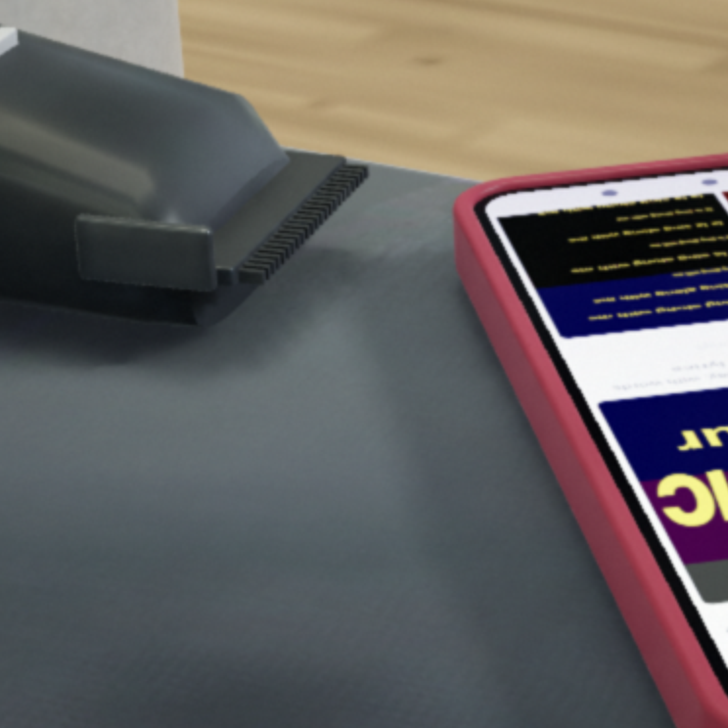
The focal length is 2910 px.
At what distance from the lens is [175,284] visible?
0.426 meters

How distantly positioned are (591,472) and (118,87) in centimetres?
12.4

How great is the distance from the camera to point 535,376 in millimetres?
392

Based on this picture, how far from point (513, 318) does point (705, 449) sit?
0.047 meters

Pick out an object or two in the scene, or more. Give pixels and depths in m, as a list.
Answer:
- black hair clipper [67,167]: 0.432 m

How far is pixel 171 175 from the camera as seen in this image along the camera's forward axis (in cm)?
43.5

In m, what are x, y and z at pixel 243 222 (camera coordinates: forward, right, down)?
(0.441, -0.018, -0.022)

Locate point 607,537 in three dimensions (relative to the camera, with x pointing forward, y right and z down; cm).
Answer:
(35.5, 3.0, 2.1)

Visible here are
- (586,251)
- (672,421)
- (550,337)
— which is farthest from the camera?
(586,251)

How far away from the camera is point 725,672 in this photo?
12.62 inches

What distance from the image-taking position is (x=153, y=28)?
88.2 centimetres

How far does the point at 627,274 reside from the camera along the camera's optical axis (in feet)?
1.387

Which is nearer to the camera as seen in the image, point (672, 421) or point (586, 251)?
point (672, 421)

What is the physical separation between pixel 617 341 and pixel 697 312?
0.015 m

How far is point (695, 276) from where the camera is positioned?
16.56 inches

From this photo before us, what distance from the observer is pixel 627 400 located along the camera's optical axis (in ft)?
1.262

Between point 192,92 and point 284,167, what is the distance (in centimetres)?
1.9

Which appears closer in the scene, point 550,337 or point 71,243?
point 550,337
